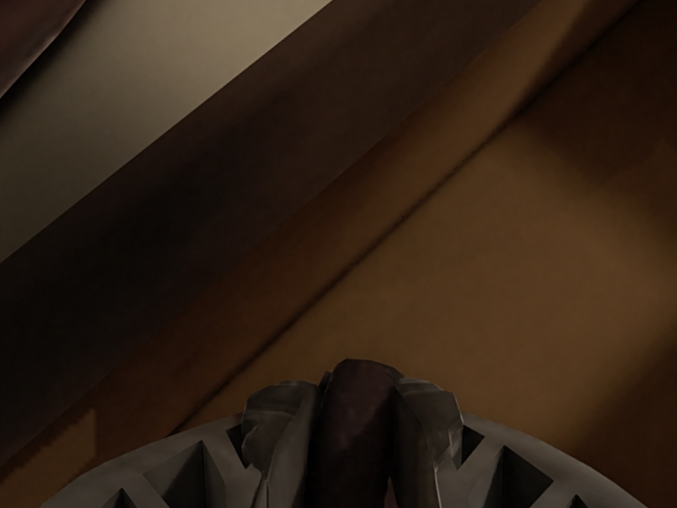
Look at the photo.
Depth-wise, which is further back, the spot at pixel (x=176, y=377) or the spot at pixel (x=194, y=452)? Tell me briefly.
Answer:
The spot at pixel (x=176, y=377), by depth.
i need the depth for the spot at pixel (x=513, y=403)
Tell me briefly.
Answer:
The depth is 0.169 m.
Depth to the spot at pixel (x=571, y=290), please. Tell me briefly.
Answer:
The spot at pixel (x=571, y=290) sits about 0.177 m away.
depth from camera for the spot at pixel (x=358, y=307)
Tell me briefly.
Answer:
Its depth is about 0.180 m.
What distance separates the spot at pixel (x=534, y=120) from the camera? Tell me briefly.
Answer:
Roughly 0.194 m.
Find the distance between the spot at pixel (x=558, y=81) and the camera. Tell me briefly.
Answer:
Around 0.197 m.
